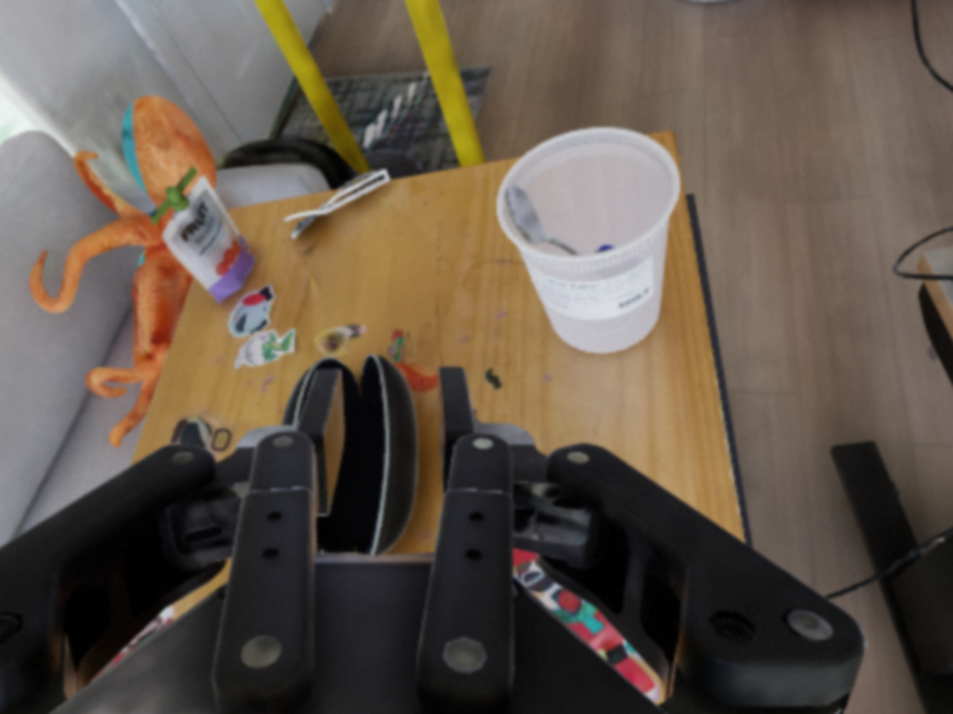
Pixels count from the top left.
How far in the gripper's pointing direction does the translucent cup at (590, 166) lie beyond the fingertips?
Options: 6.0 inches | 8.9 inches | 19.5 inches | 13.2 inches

13.2 inches

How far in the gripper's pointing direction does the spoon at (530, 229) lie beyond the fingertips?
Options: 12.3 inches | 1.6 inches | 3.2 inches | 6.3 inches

12.3 inches

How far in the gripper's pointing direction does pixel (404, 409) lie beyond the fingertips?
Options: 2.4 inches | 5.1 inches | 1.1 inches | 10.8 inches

10.8 inches

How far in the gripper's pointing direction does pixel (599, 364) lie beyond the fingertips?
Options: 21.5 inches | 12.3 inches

12.3 inches

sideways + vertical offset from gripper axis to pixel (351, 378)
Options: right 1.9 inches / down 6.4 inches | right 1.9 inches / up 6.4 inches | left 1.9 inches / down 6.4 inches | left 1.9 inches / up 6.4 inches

left 1.9 inches / down 6.4 inches

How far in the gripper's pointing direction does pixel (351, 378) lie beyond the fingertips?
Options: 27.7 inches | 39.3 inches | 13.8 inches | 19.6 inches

13.8 inches

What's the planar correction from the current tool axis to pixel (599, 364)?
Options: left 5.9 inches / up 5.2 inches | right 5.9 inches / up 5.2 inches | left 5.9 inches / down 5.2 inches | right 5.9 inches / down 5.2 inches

right 5.9 inches / down 5.2 inches

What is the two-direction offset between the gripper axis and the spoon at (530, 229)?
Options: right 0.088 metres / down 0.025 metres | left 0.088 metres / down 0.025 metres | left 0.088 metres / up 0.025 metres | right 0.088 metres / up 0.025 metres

right 0.088 metres / down 0.025 metres

